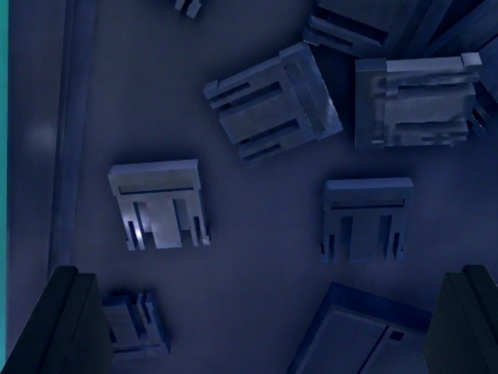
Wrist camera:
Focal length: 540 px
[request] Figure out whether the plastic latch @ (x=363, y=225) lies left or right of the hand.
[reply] right
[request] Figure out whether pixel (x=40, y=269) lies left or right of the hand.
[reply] left
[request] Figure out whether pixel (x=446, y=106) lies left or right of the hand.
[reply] right
